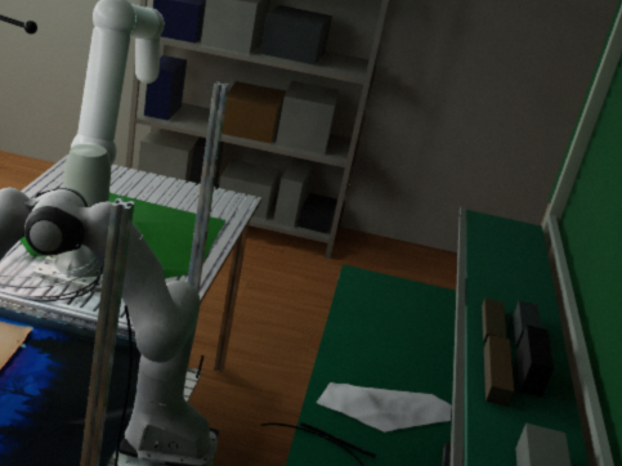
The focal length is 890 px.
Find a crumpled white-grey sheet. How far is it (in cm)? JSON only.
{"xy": [417, 411], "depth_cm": 244.4}
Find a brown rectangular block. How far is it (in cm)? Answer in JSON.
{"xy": [505, 388], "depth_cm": 196.7}
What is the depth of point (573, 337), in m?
2.21
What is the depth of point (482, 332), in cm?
226.3
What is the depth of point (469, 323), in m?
2.29
